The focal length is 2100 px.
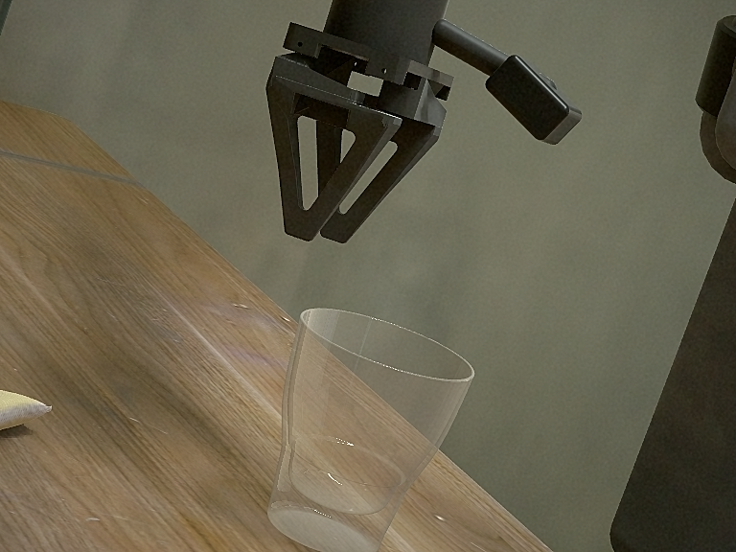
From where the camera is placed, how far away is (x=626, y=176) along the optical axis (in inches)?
89.03

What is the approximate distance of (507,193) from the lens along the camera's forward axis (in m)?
2.203

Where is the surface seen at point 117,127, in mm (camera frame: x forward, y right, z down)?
(1992, -237, -140)

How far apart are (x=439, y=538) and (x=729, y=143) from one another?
375 millimetres

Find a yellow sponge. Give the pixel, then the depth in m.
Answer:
(30, 409), 1.061 m

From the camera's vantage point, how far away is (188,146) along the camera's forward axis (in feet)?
6.657

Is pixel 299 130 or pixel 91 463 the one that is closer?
pixel 91 463

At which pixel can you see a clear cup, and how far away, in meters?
(368,396), 1.020 meters

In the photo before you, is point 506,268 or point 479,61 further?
point 506,268

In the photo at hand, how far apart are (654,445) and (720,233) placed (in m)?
0.960

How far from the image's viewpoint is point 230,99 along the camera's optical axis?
6.669ft

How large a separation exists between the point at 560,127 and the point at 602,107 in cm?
119.4

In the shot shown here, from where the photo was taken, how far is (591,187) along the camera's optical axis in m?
2.246

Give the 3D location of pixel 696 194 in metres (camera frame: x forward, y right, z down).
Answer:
(2.309, 0.360, -0.090)

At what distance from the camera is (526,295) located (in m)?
2.254

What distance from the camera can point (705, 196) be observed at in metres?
2.316

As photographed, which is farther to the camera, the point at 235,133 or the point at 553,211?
the point at 553,211

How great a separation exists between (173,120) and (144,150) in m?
0.041

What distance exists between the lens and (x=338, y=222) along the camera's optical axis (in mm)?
1112
